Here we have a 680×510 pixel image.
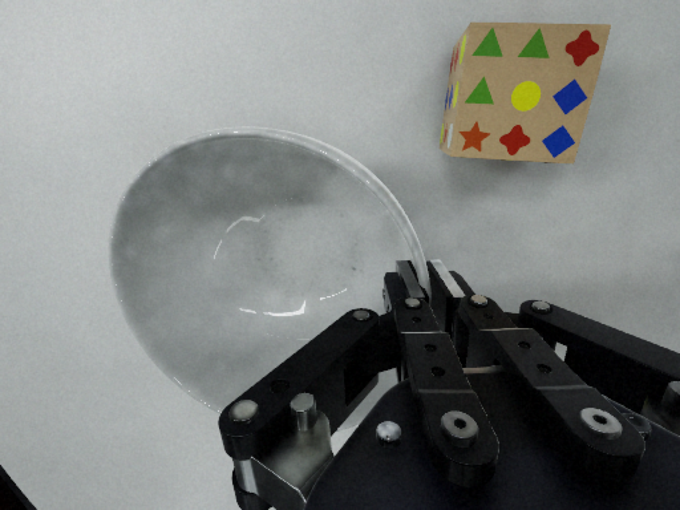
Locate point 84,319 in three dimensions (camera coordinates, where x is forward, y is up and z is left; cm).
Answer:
(30.7, -5.5, 22.0)

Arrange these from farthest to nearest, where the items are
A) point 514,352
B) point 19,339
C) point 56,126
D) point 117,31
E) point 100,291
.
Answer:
1. point 19,339
2. point 100,291
3. point 56,126
4. point 117,31
5. point 514,352

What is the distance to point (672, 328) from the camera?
0.754 ft

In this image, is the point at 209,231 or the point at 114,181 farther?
the point at 114,181

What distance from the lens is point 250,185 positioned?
205 mm

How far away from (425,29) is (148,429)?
1.315 ft

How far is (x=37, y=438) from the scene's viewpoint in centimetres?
37.7

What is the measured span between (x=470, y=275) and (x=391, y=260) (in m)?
0.070

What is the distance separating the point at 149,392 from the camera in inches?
12.83

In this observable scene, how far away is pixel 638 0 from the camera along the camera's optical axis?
17.6cm

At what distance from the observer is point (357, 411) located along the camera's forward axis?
175 millimetres

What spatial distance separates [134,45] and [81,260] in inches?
6.65

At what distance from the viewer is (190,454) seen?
34.7cm

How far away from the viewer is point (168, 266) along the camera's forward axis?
20.0 centimetres

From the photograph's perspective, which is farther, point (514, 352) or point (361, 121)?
point (361, 121)

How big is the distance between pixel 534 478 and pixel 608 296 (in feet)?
0.702

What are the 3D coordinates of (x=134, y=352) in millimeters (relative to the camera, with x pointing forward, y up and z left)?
(312, -85, 179)

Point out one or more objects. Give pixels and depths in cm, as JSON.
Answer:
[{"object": "patterned cube", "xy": [531, 69], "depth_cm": 14.8}]
